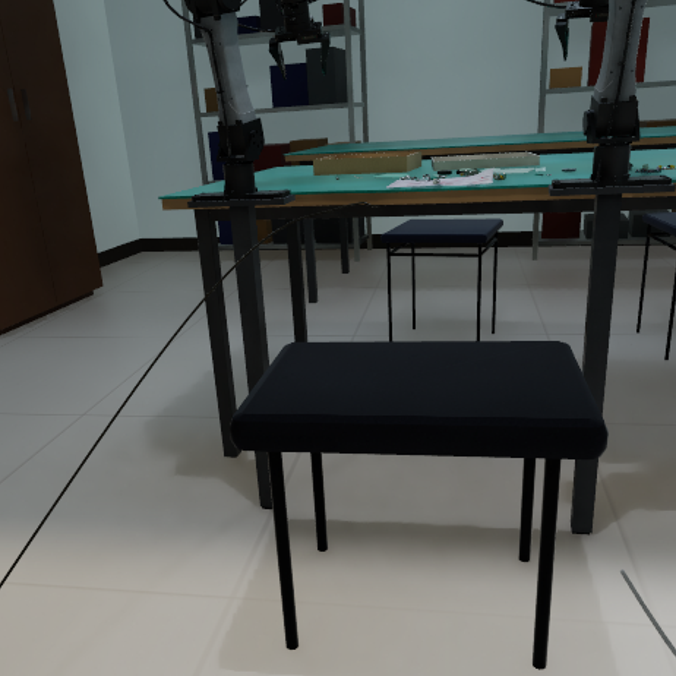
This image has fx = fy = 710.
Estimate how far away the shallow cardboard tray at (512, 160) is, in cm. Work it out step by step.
Actual size ≈ 28.1 cm
Opposite edges: (431, 164), (539, 158)
Apparent size = √((539 - 431)² + (164 - 158)²) = 108 px
Distance from the camera = focal length × actual size / apparent size = 710 × 28.1 / 108 = 184.7 cm
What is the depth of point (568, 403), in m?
1.062
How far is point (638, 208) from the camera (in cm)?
152.1
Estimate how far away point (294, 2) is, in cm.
150.5
